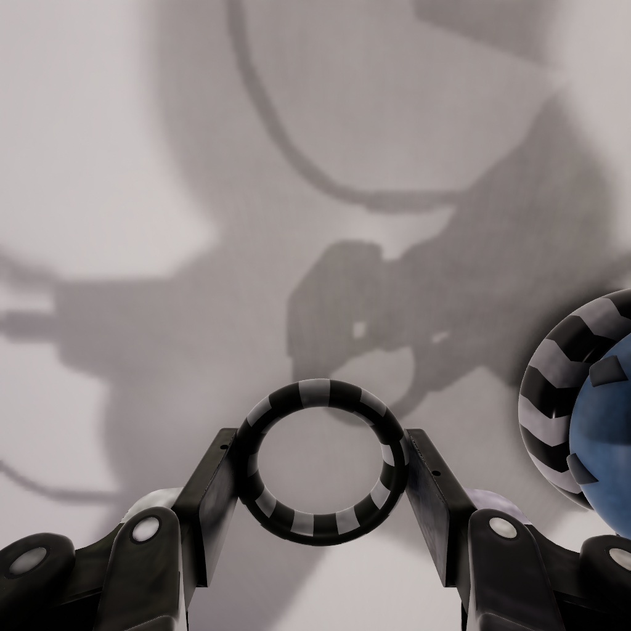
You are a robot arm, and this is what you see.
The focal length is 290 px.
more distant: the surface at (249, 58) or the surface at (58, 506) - the surface at (58, 506)
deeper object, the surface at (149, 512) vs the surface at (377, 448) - the surface at (377, 448)
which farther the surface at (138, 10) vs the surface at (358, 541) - the surface at (358, 541)
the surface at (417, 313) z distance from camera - 14 cm
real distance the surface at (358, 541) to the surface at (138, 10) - 27 cm
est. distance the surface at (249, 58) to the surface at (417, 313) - 13 cm
